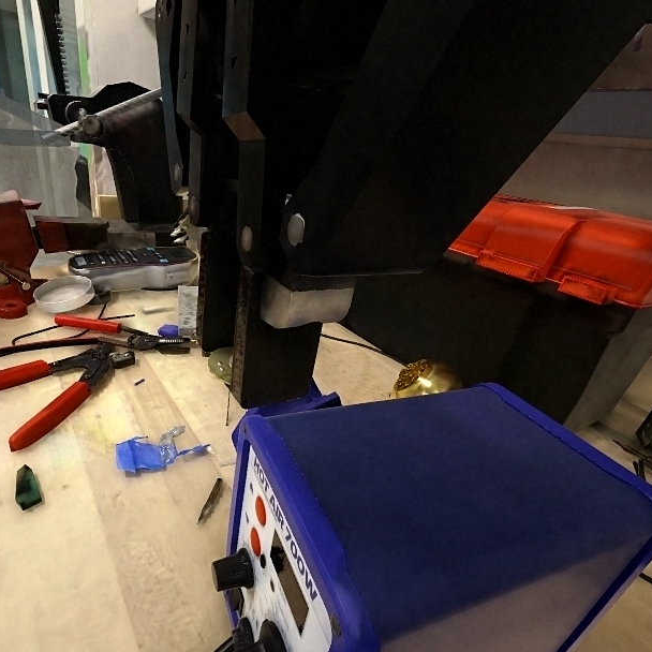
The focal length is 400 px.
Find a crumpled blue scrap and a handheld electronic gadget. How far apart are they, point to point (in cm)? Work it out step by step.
Crumpled blue scrap: pixel (167, 455), depth: about 32.0 cm
Handheld electronic gadget: pixel (148, 266), depth: about 63.1 cm
Gap in the image plane: about 24.1 cm
Depth gap = 63.1 - 32.0 = 31.1 cm
Straight-line distance = sqrt(gap in the image plane^2 + depth gap^2) = sqrt(24.1^2 + 31.1^2) = 39.3 cm
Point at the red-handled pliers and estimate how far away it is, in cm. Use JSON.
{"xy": [72, 401], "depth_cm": 36.5}
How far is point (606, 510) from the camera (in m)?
0.15
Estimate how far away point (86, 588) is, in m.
0.23
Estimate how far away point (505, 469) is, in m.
0.16
